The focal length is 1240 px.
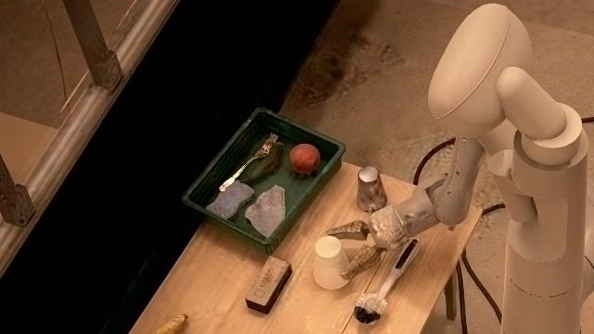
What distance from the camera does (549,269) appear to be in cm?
214.8

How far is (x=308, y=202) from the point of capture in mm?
2929

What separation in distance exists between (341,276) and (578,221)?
822 mm

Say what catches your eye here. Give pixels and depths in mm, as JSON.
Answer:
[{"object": "grey cloth", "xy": [265, 209], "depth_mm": 2941}, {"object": "red fruit", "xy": [300, 159], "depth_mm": 2964}, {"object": "rectangular block", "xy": [269, 289], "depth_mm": 2783}, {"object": "white cup", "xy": [329, 274], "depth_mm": 2772}]

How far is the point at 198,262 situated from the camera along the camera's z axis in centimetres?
290.0

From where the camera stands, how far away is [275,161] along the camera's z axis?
9.890ft

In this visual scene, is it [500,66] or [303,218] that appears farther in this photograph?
[303,218]

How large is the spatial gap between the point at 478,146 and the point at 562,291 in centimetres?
49.4

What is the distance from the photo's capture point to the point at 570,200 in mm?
2006

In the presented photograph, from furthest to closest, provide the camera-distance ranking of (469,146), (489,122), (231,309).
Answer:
(231,309)
(469,146)
(489,122)

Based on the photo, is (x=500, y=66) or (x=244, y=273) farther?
(x=244, y=273)

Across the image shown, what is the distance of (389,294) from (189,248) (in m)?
0.491

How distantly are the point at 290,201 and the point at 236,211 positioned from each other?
0.133 metres

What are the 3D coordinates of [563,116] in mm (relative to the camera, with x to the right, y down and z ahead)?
(413, -78, 1921)

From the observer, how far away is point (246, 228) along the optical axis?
115.58 inches

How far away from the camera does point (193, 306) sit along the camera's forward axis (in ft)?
9.272

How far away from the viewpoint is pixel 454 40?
1.957 meters

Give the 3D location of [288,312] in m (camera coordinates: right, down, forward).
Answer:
(-0.020, 0.326, 2.787)
